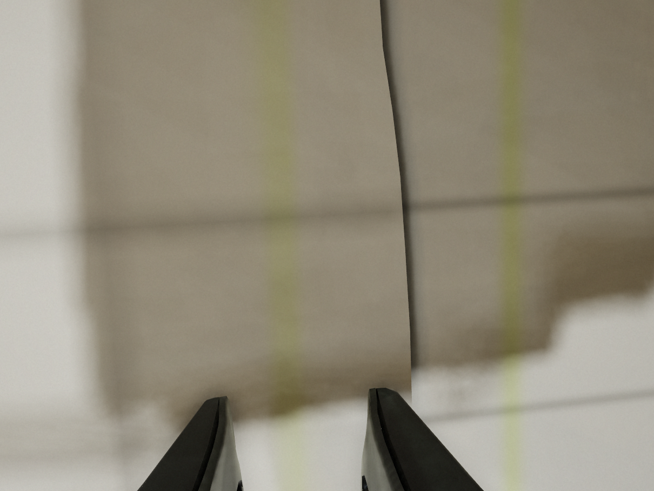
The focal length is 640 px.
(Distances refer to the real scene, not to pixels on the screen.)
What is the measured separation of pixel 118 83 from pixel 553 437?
0.107 meters

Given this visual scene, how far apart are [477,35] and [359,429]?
0.076 meters

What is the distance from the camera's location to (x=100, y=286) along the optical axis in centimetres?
11.0

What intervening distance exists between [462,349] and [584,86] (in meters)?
0.055

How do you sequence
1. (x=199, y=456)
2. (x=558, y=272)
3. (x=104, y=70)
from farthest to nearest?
(x=558, y=272), (x=104, y=70), (x=199, y=456)

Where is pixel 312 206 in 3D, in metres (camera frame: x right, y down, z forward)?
(-0.003, -0.007, 0.113)

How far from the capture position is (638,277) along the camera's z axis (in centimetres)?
13.0

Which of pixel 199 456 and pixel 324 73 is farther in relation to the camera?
pixel 324 73

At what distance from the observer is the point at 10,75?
10.3 cm

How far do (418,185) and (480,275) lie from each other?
2.2 cm

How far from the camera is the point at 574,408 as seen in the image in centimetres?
13.2

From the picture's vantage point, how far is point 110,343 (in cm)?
11.1

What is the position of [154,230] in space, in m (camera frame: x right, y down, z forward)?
(-0.030, -0.003, 0.110)

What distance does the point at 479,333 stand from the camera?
0.413ft

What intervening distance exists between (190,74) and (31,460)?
0.072 meters

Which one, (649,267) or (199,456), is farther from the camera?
(649,267)

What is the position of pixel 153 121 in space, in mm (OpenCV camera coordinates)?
(-29, -21, 108)

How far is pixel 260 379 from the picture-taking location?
116 millimetres

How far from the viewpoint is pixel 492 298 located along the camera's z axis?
125 millimetres

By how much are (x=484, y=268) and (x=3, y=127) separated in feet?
0.290

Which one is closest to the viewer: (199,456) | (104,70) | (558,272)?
(199,456)

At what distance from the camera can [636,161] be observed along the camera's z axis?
4.96 inches

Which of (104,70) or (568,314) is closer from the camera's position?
(104,70)
